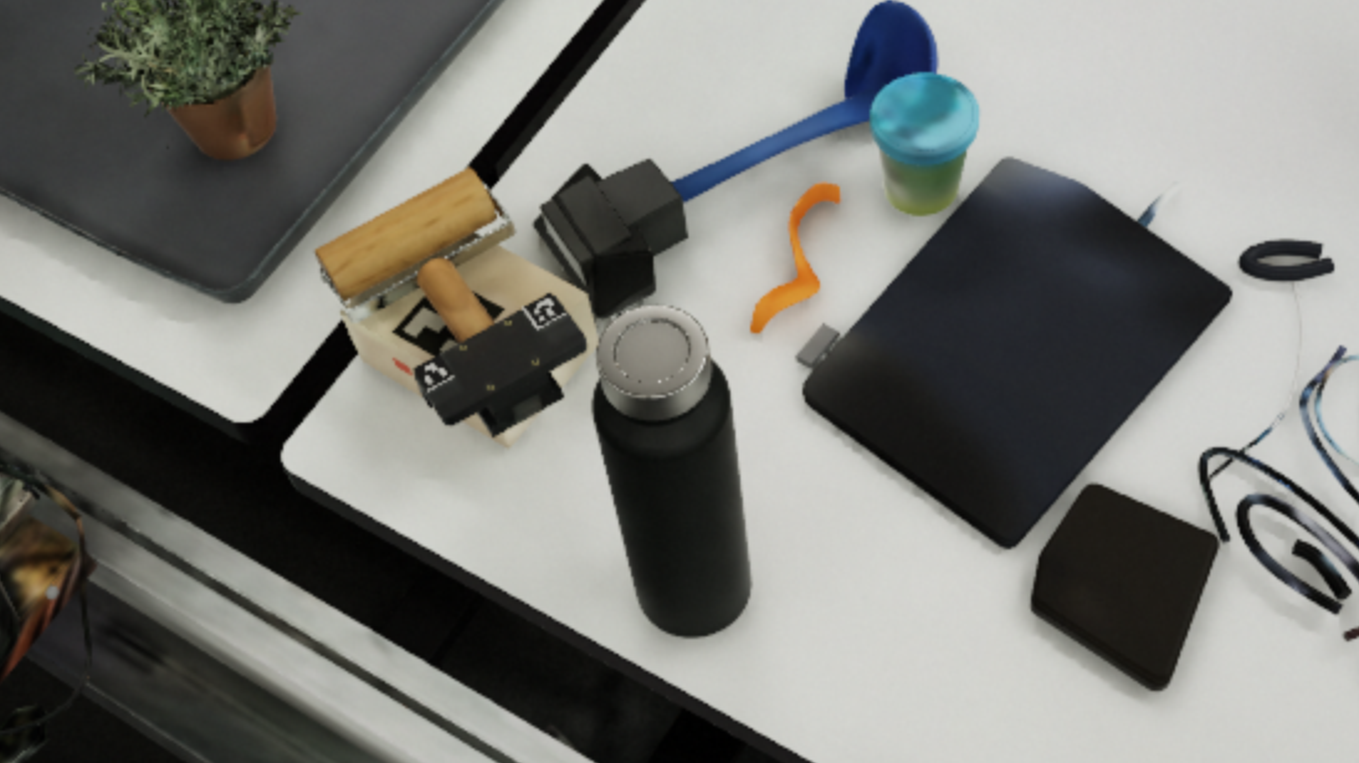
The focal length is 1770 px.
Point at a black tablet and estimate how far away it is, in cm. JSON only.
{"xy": [980, 344], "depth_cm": 116.0}
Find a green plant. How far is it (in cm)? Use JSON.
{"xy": [199, 68], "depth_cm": 121.8}
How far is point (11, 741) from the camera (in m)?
1.207
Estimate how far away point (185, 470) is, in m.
2.111
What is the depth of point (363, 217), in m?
1.279
